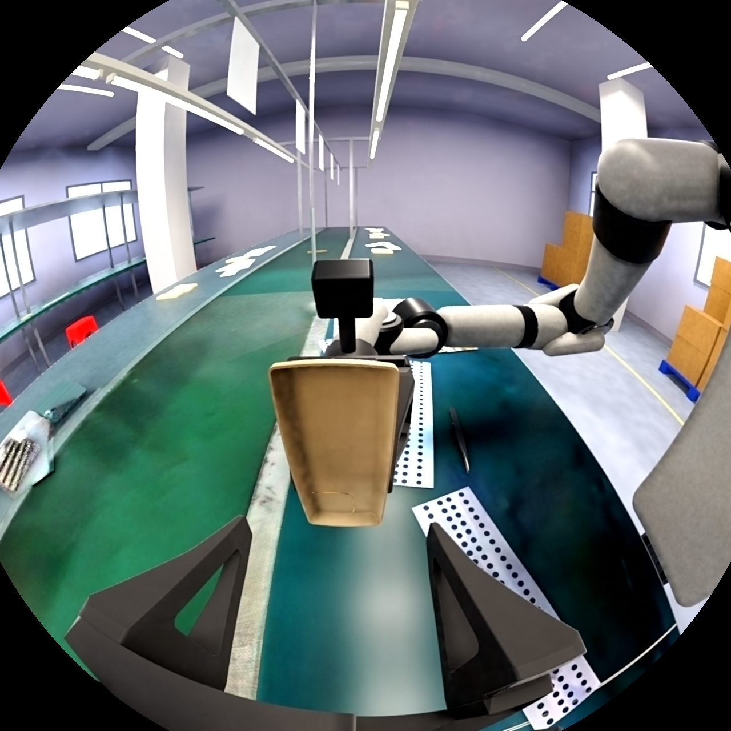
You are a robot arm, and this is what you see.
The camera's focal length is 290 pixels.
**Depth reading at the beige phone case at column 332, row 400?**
Around 0.132 metres

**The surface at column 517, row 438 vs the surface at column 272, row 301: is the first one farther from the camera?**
No

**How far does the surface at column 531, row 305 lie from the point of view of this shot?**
Around 0.360 metres

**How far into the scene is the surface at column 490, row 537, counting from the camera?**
Around 0.252 metres

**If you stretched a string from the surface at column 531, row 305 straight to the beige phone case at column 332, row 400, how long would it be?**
Around 0.359 metres

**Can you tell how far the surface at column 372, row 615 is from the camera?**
Around 0.189 metres

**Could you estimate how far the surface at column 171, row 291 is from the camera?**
Around 1.116 metres

